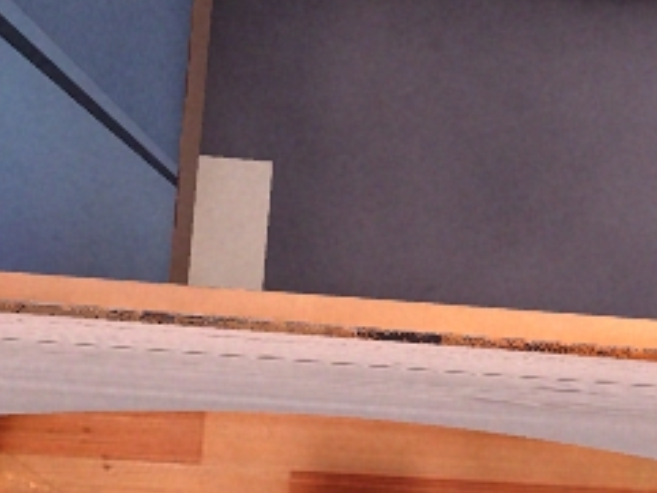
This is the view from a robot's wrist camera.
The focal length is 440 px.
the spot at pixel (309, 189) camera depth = 0.71 meters
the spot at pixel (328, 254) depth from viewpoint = 0.69 meters
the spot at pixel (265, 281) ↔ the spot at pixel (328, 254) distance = 0.11 meters
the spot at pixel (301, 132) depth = 0.73 meters
